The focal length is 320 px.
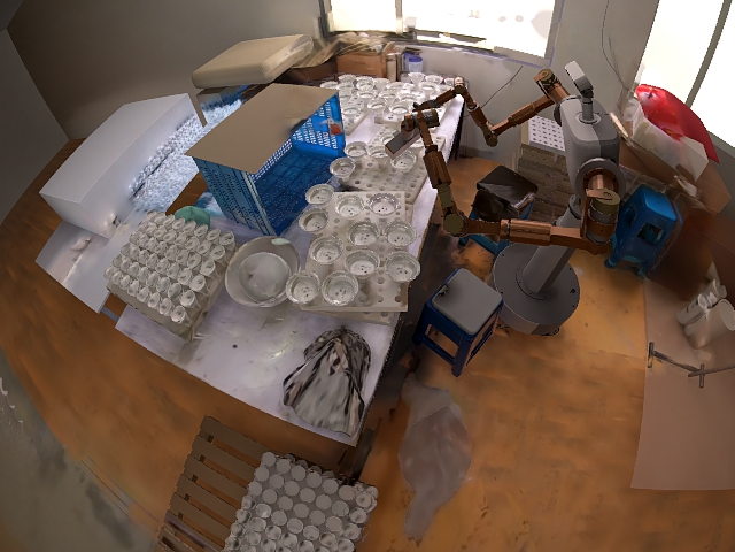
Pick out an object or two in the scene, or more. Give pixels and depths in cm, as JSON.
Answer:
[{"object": "white lamp housing", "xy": [392, 204], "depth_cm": 122.4}, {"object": "stool seat cushion", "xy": [458, 300], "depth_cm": 141.7}, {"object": "small white lamps", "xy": [132, 269], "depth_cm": 109.9}, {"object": "blue plastic crate", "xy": [269, 125], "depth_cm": 112.2}, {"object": "plastic bag", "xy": [432, 484], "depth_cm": 140.5}]

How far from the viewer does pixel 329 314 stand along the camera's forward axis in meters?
1.122

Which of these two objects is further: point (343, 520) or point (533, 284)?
point (533, 284)

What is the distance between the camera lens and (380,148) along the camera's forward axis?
1468mm

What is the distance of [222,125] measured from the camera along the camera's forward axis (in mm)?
1177

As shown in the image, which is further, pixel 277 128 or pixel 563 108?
pixel 277 128

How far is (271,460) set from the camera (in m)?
1.123

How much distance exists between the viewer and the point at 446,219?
847 mm

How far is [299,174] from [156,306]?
0.930 m

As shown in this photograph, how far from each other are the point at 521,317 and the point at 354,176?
1.093 m

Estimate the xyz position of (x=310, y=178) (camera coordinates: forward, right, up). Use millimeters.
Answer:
(1519, -279, 477)

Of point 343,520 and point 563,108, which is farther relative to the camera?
point 343,520

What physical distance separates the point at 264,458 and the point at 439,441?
904mm

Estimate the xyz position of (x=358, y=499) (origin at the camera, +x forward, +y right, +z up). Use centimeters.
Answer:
(102.9, -3.3, -85.5)

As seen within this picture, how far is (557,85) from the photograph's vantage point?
102.3cm

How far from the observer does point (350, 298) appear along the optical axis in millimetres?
1026

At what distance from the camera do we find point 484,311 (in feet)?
4.524

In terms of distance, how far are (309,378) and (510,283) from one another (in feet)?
3.916
